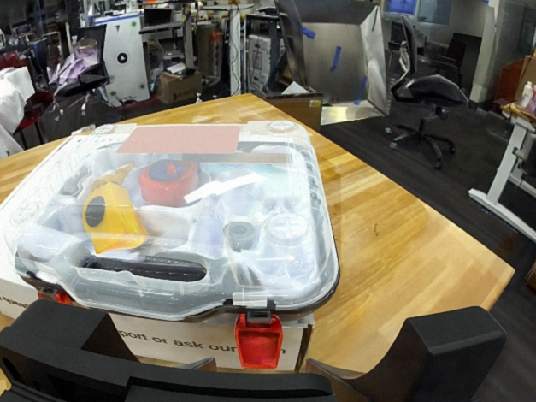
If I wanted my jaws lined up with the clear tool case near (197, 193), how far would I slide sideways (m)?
It's 0.047 meters left.
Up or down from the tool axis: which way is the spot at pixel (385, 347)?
It's down in the gripper's frame.
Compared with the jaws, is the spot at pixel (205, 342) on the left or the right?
My answer: left.
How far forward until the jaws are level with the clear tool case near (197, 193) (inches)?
4.0 inches or so.
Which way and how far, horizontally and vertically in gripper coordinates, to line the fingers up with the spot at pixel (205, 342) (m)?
It's 0.052 meters left and 0.073 meters down.
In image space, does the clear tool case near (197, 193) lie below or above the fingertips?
The clear tool case near (197, 193) appears above the fingertips in the 2D image.
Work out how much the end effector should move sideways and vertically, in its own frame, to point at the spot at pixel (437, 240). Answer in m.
You'd move 0.283 meters right and 0.087 meters down.
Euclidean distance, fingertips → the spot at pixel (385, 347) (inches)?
It measures 9.2 inches.
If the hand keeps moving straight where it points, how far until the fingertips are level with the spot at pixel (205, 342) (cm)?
8.5 centimeters from the fingertips.
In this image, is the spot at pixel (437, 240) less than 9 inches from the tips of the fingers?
No
